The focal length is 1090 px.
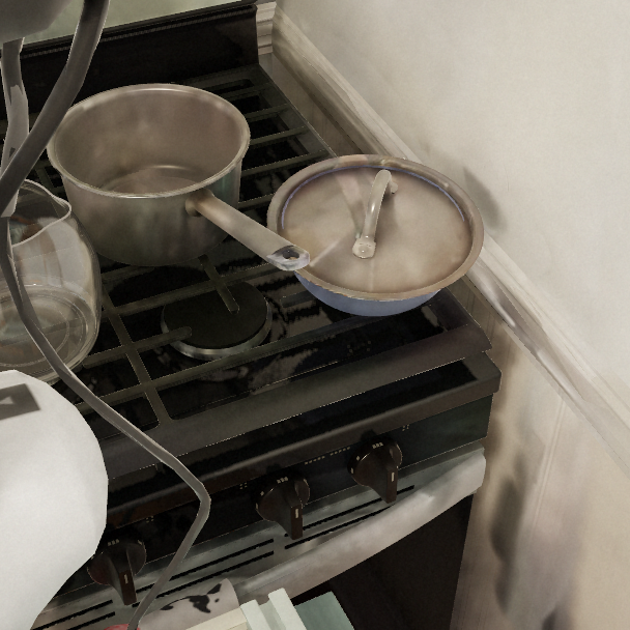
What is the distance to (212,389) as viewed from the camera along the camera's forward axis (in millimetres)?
1017

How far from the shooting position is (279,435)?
944 mm

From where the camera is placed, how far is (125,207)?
3.232 ft

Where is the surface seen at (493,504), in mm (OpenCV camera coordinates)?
(207, 219, 1260)

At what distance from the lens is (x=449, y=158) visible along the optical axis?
114.1 cm

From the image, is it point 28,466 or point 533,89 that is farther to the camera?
point 533,89

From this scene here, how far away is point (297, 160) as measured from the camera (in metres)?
1.181

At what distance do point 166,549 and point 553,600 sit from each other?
0.462 meters

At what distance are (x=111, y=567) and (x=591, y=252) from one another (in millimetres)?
489

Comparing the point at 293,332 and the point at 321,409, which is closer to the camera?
the point at 321,409

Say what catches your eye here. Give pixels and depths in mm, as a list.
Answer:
- stove knob (278, 493): 955 mm
- steel saucepan (178, 209): 995 mm
- metal pot lid (366, 246): 947 mm

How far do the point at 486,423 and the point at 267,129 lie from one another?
458mm

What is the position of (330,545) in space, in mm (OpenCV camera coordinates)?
(14, 212, 1001)

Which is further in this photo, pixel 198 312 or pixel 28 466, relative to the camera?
pixel 198 312

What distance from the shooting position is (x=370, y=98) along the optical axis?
1280 mm

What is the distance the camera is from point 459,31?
1.051 metres

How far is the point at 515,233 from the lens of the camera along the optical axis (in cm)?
105.8

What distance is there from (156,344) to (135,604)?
240 millimetres
